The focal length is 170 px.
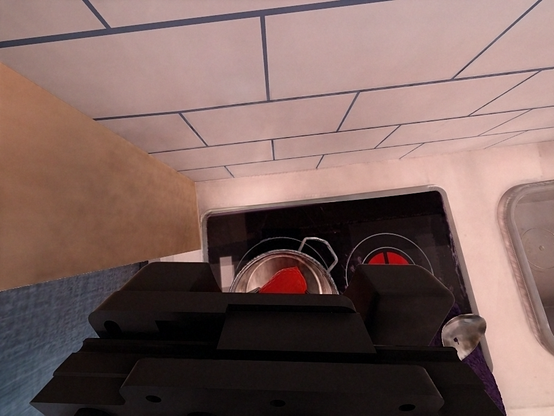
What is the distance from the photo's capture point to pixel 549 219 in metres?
0.248

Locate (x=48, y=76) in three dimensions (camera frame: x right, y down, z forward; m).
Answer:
(-0.090, -0.052, 0.067)

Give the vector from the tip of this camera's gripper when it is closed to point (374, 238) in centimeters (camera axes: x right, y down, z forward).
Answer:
(10.2, -4.1, 3.3)

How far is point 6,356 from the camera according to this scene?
0.128m

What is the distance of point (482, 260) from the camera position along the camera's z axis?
0.182m

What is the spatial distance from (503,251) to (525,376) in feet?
0.392

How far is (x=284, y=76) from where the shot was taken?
78 millimetres

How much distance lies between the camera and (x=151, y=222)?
0.122 meters

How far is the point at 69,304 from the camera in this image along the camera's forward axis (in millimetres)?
169

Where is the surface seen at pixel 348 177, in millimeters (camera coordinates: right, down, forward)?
(84, -35, 199)

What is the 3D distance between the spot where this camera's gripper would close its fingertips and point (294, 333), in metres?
0.128

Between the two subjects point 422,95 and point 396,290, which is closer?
point 396,290

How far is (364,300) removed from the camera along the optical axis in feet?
0.153

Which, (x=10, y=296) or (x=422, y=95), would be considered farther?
(x=10, y=296)

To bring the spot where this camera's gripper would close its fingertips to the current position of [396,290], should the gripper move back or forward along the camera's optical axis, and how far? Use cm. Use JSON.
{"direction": "back", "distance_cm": 10.9}

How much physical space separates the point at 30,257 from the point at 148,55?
86 mm

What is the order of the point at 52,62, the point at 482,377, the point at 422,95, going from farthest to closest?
the point at 482,377 → the point at 422,95 → the point at 52,62

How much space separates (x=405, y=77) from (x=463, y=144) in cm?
16.3

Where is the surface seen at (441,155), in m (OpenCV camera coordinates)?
(0.195, -0.062, 0.200)

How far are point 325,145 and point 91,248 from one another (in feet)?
0.544

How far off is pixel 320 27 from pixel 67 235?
0.429 feet

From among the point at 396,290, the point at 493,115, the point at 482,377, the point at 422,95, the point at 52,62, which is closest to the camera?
the point at 396,290

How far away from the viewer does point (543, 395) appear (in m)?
0.163

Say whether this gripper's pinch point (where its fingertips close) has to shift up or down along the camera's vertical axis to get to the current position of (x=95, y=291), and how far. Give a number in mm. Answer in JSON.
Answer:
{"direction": "down", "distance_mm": 21}

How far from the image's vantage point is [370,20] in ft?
0.198

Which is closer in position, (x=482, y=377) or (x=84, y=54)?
(x=84, y=54)

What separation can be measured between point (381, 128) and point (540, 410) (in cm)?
30.8
